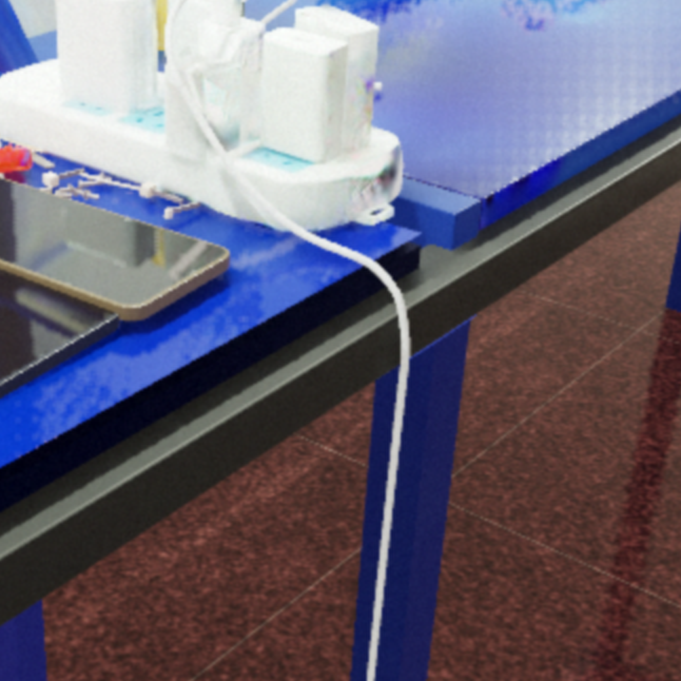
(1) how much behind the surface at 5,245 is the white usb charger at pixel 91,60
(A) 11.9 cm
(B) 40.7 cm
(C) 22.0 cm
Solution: (A) 11.9 cm
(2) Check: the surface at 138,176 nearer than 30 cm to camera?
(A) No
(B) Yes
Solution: (A) No
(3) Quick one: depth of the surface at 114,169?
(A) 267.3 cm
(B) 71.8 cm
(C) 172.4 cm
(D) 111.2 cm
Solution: (B) 71.8 cm
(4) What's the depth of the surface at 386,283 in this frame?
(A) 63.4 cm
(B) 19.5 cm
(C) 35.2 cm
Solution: (A) 63.4 cm
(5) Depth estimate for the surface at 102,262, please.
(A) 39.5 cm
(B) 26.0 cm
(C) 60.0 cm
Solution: (C) 60.0 cm
